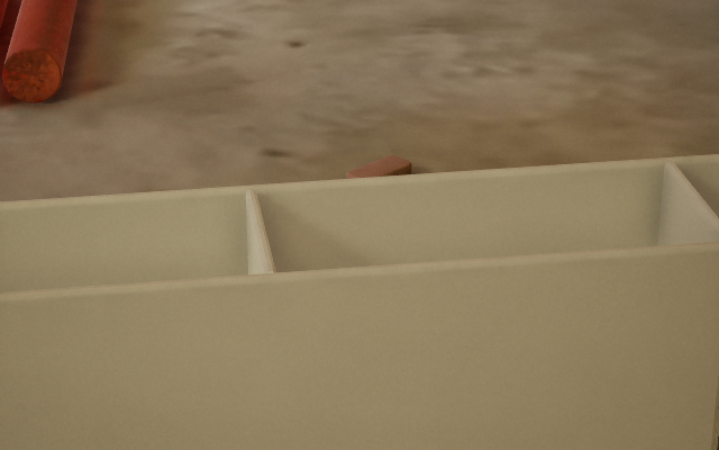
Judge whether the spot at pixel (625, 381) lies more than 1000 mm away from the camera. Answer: No
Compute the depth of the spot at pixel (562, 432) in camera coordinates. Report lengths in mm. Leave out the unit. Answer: 447
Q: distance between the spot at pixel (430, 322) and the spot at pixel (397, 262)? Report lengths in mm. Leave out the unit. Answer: 54
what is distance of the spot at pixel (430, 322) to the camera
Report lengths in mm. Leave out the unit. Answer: 427
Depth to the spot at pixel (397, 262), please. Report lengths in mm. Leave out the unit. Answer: 479
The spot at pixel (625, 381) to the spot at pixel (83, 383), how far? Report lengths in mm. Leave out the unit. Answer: 139
